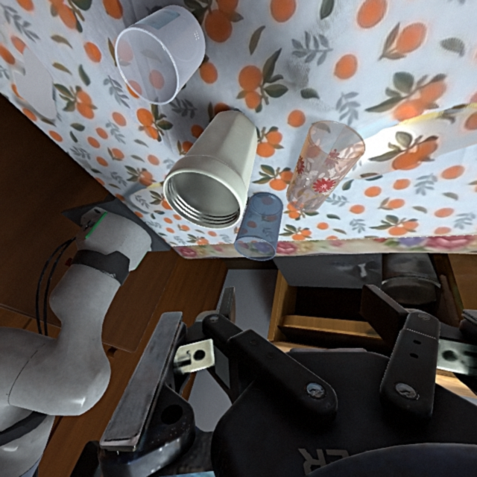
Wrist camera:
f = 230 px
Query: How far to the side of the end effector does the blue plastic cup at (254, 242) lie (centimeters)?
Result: From here, 2.3 cm left.
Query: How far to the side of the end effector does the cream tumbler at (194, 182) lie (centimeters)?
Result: From here, 10.2 cm left.
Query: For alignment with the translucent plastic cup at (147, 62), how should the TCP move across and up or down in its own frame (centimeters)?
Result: In the gripper frame, pointing the fingers straight at the translucent plastic cup at (147, 62) calls for a shift of 13.9 cm left and 19.8 cm up.
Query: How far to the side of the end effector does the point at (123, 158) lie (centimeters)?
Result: From here, 25.8 cm left.
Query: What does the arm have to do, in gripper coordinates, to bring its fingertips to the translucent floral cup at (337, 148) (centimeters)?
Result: Go 7.9 cm right, 12.1 cm up and 16.1 cm forward.
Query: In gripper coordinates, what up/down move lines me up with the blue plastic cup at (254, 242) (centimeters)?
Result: The gripper's vertical error to the blue plastic cup at (254, 242), expressed in its own frame, is 2.2 cm down.
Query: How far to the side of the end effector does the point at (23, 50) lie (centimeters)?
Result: From here, 32.5 cm left.
